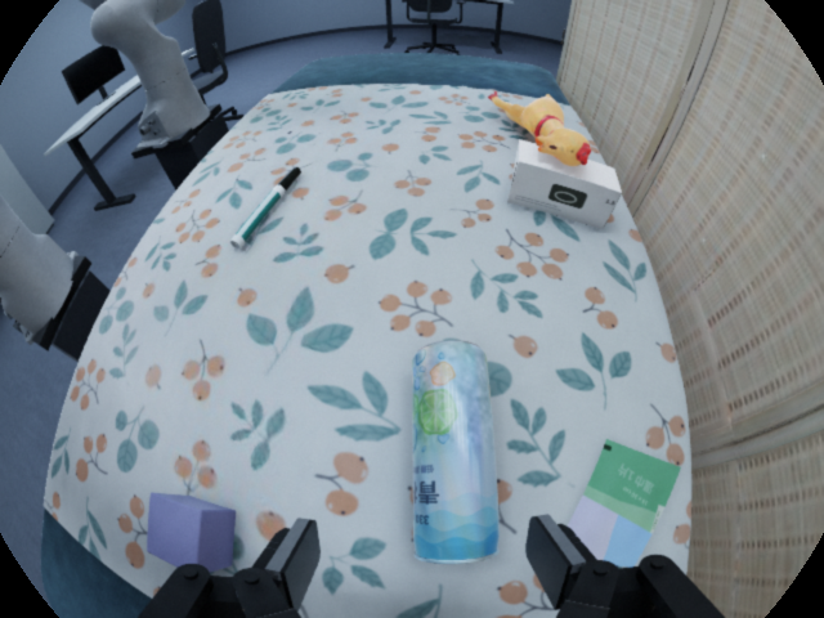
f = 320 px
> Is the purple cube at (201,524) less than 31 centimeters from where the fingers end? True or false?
True.
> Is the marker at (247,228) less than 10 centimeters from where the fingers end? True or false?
False.
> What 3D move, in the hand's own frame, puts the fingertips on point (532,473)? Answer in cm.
8.8 centimeters right, 2.6 centimeters down and 10.9 centimeters forward.
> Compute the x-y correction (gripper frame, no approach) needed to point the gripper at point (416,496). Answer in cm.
0.2 centimeters left and 1.9 centimeters down.
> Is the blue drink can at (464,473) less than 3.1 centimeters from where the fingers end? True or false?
False.
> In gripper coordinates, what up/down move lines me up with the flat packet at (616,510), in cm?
6.4 centimeters down.
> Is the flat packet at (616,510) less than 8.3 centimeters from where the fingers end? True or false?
False.
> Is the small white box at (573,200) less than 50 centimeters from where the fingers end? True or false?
True.
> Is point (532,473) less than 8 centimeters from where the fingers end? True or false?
False.
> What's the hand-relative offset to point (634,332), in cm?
22.2 centimeters right, 8.1 centimeters up and 16.0 centimeters forward.
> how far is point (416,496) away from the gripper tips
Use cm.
About 7.3 centimeters.
